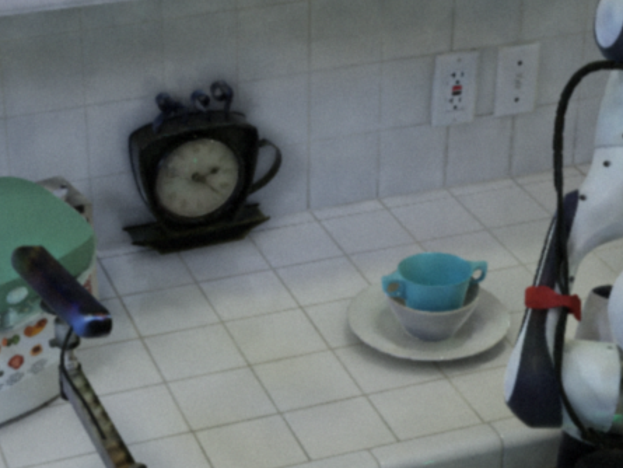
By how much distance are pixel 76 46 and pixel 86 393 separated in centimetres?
65.5

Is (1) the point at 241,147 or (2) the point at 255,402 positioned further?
(1) the point at 241,147

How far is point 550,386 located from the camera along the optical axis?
172.8 centimetres

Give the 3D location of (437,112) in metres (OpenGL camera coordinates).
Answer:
(0.188, 0.181, -2.435)

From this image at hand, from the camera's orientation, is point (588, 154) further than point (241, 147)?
Yes

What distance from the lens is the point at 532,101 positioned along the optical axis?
8.167 ft

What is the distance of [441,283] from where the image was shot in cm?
214.1

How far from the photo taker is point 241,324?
7.071ft

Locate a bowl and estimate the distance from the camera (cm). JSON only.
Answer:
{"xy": [447, 322], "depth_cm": 206.8}

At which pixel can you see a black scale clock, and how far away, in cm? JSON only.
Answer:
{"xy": [200, 182], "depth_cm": 228.6}

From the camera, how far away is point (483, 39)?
2413mm

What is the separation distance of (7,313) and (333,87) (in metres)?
0.711

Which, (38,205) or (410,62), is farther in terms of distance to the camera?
(410,62)

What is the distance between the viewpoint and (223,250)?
2.332 metres

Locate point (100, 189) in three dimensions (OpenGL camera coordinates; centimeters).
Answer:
(-29.9, 6.2, -229.0)

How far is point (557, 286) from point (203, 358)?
0.530 meters

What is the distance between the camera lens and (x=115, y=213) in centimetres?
231.7

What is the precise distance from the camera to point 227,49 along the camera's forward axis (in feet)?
7.436

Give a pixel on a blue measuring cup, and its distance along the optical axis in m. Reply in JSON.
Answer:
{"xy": [443, 280], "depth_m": 2.140}

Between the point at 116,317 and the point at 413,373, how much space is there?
0.410 metres
